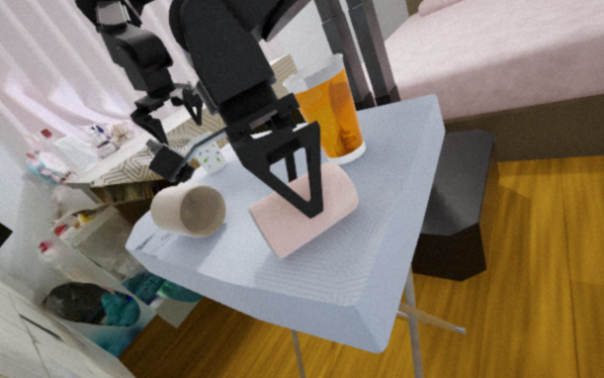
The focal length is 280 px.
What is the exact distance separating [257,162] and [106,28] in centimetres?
51.4

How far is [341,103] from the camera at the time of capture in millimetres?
360

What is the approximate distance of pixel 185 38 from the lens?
21.8 centimetres

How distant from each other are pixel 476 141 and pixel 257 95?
1100mm

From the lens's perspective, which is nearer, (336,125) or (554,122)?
(336,125)

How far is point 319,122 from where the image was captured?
1.221 ft

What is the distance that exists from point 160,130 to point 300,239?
0.441 meters

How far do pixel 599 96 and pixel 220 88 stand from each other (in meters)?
1.391

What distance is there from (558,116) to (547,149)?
0.505 feet

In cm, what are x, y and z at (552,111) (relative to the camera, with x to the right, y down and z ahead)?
(96.9, -30.1, 106.7)

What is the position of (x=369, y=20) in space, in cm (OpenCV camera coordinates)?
(19.2, -48.3, 79.2)

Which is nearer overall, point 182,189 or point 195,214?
point 182,189

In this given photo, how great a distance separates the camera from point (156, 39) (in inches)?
20.46

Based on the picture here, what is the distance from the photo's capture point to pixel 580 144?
108.9 centimetres

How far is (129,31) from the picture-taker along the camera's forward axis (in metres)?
0.516

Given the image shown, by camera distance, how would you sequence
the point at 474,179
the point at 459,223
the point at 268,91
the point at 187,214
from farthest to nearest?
the point at 474,179, the point at 459,223, the point at 187,214, the point at 268,91

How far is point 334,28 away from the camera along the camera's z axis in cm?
84.1

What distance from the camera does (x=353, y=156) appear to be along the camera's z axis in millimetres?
402

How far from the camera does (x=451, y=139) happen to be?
116.2cm

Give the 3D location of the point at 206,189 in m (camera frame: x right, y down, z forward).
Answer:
(-0.146, 0.001, 0.423)

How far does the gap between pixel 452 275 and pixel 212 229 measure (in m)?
0.800

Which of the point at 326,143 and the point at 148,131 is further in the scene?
the point at 148,131

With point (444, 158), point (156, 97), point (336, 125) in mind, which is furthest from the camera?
point (444, 158)
